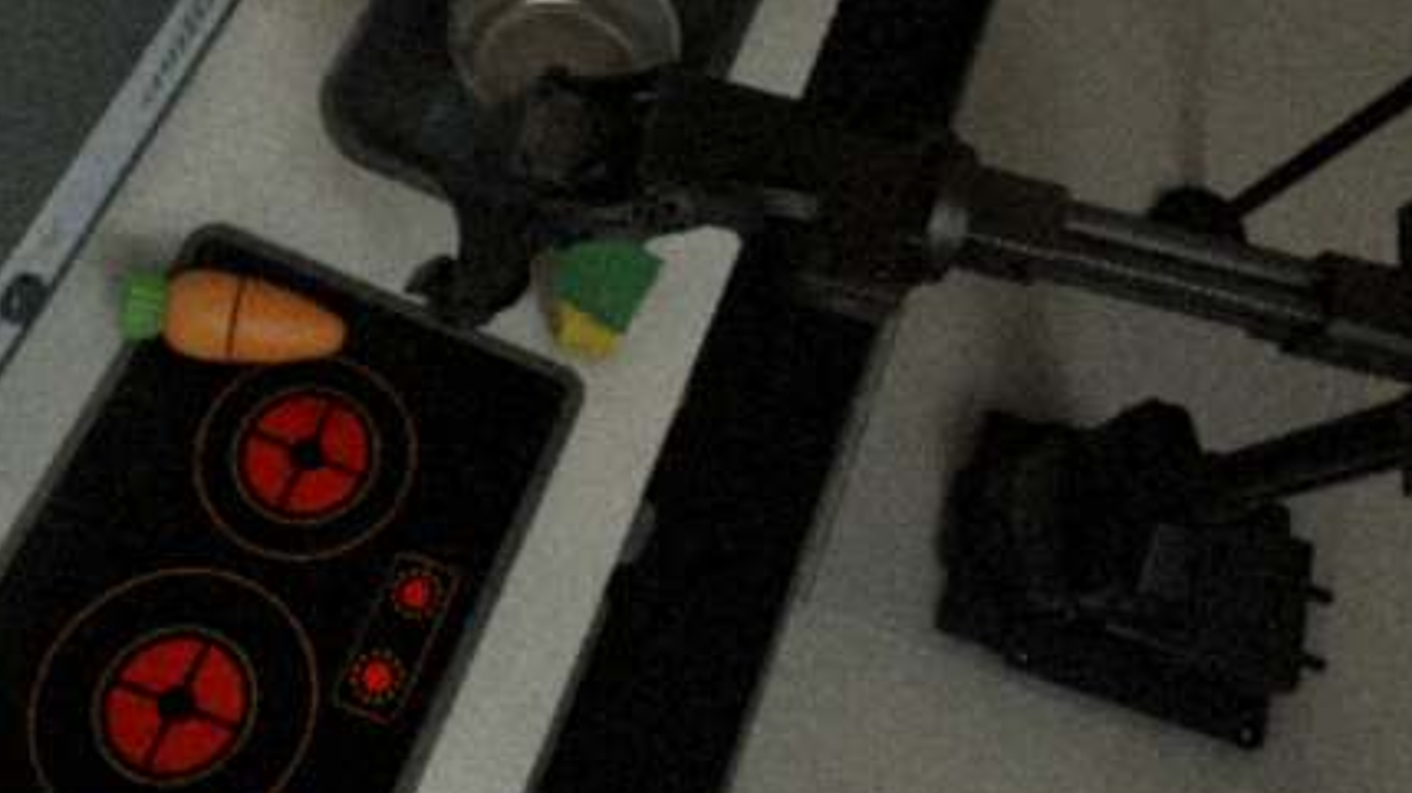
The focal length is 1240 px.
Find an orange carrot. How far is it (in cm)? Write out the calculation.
Location: (271, 317)
Edges: (230, 319), (341, 319)
Size in the image = 341 - 230 = 111 px
Real size: about 4.6 cm
Distance = focal length * real size / size in the image = 1240 * 4.6 / 111 = 51.4 cm
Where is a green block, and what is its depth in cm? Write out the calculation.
Location: (587, 268)
Edges: (566, 253), (645, 299)
Size in the image = sqrt((645 - 566)^2 + (299 - 253)^2) = 91 px
Real size: about 3.8 cm
Distance = focal length * real size / size in the image = 1240 * 3.8 / 91 = 51.8 cm
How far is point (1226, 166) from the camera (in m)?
0.856
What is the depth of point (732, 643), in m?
1.110
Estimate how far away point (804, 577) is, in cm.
70.1
